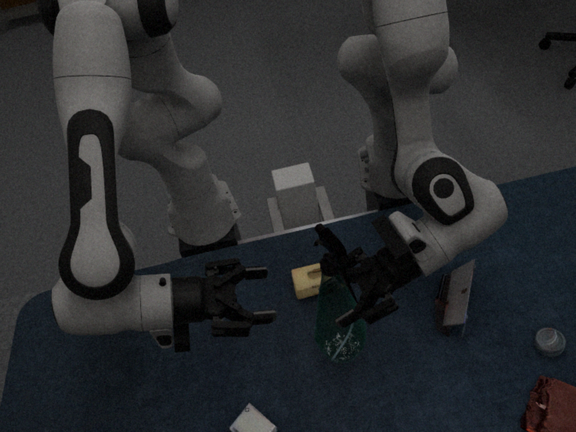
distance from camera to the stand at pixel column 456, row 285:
119.4 cm
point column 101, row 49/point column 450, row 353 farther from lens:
point column 450, row 353
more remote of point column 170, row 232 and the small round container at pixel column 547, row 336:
point column 170, row 232
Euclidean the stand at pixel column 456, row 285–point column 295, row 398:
39.5 cm
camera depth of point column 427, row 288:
124.3 cm
